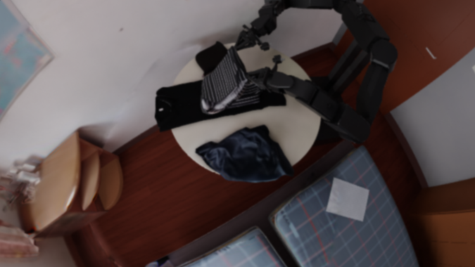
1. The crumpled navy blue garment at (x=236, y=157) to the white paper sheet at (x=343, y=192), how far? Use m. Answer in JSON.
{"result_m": 0.709}
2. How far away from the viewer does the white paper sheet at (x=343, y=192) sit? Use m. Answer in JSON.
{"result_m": 1.032}
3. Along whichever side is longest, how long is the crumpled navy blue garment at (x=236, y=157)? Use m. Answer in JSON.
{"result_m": 0.350}
